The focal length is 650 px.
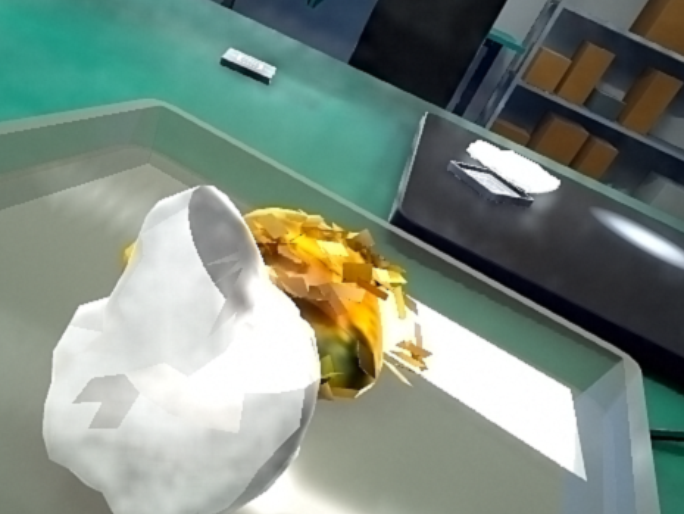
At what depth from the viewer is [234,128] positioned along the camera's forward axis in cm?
34.1

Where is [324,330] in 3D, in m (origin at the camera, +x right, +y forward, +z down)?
(-0.006, 0.176, 0.020)

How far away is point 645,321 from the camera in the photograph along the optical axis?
0.310 meters

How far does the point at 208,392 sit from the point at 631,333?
23.7 centimetres

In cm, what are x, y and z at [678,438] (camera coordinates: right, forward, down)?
(11.3, 24.5, 6.4)

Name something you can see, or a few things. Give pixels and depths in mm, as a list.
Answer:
- white irregular slab (519, 170): 443 mm

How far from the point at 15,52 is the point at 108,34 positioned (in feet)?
0.333

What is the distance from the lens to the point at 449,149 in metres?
0.445

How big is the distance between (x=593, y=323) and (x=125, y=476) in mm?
235

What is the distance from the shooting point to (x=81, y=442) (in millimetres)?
104

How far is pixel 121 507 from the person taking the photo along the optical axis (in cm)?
10.4

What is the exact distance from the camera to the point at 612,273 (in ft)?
1.169

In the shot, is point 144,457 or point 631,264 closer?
point 144,457

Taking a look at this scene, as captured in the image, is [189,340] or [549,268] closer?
[189,340]

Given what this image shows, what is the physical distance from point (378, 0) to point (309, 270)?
78.0cm

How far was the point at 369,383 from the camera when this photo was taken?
17.9 centimetres

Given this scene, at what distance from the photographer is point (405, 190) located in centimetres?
32.4
